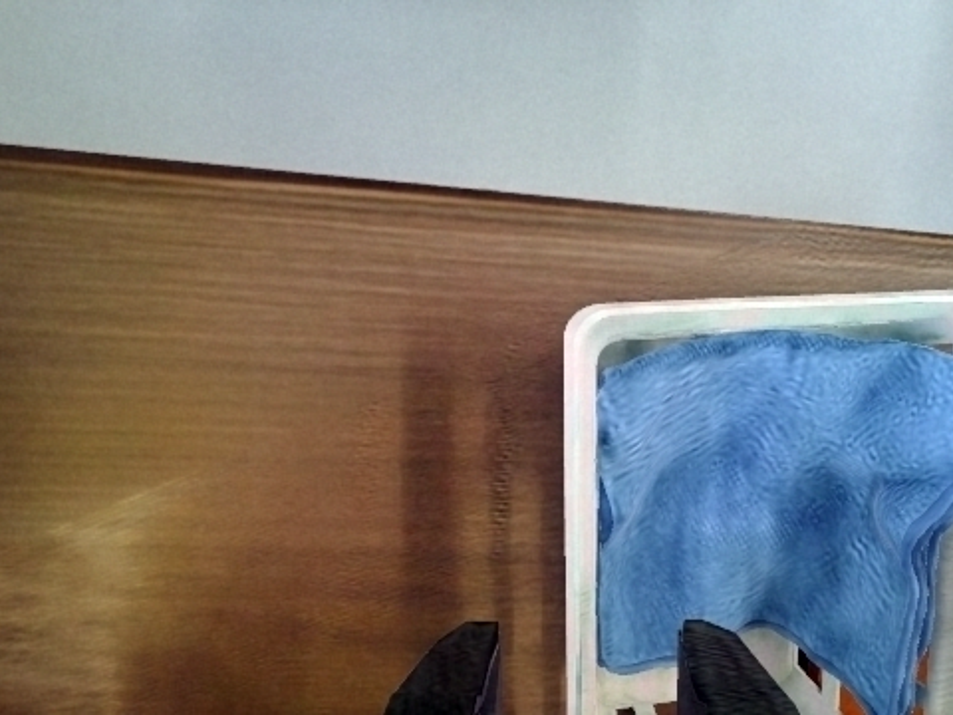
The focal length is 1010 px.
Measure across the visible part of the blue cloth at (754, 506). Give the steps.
Actual size ≈ 8.0 cm
Edges: (597, 481), (940, 536)
Size in the image = sqrt((940 - 597)^2 + (536 - 481)^2) = 347 px
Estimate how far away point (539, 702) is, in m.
0.284
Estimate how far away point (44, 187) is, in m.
0.229
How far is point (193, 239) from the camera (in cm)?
23.9
